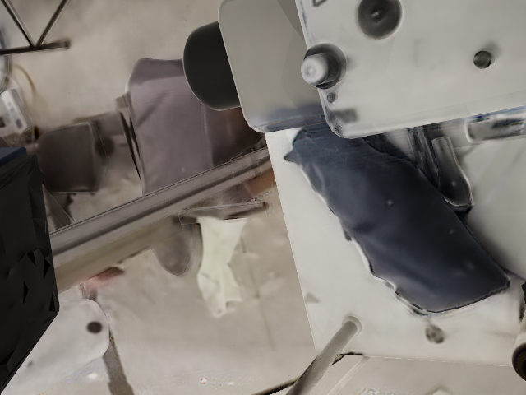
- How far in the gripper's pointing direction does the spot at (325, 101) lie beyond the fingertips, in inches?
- Still 11.5in.
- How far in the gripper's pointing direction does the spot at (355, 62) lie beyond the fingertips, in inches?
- Still 11.0in.
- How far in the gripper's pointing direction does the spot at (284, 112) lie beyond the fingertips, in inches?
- Still 13.6in.
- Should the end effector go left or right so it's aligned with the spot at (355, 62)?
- Right!
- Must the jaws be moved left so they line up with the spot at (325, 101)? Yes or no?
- no
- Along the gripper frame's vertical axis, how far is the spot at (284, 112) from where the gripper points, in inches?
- Go 1.6in down.
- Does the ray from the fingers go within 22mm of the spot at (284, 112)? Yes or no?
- no
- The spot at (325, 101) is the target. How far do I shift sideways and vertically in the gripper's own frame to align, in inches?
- You'd move 1.1in right and 1.0in down.
